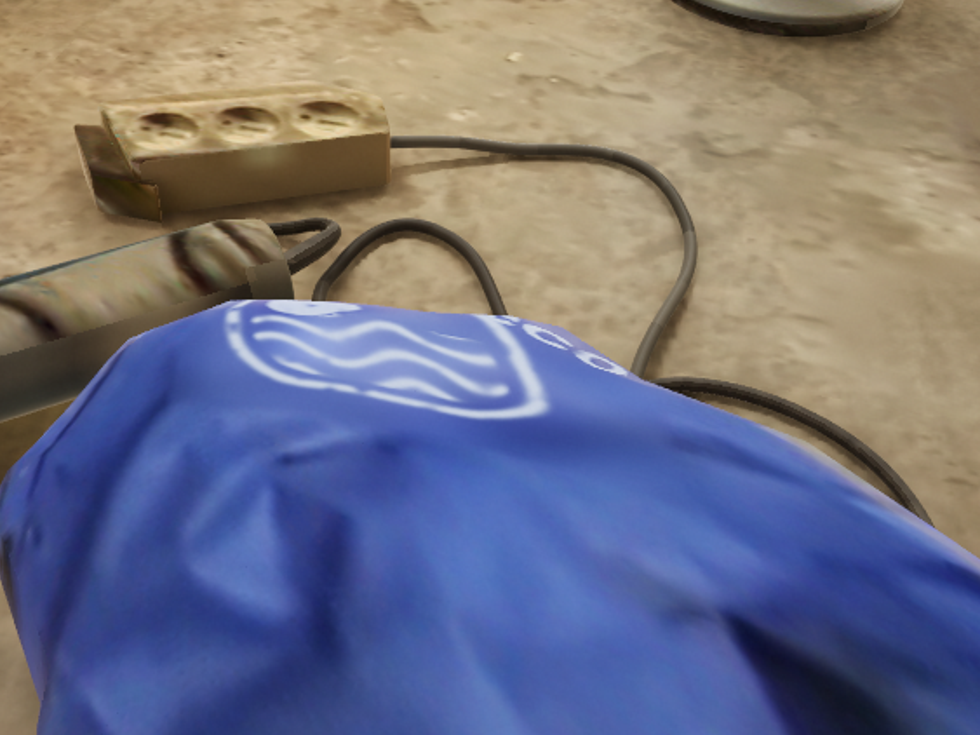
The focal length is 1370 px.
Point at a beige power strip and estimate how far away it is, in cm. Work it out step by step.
Location: (227, 141)
Opposite edges: (81, 167), (389, 133)
Span in the image = √((389 - 81)² + (167 - 133)²) = 310 px
True span ≈ 17.1 cm
Distance from the camera = focal length × true span / span in the image = 1370 × 17.1 / 310 = 75.6 cm
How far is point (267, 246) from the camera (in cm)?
65.2
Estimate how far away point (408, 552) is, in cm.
45.9
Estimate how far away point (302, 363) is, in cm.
52.6
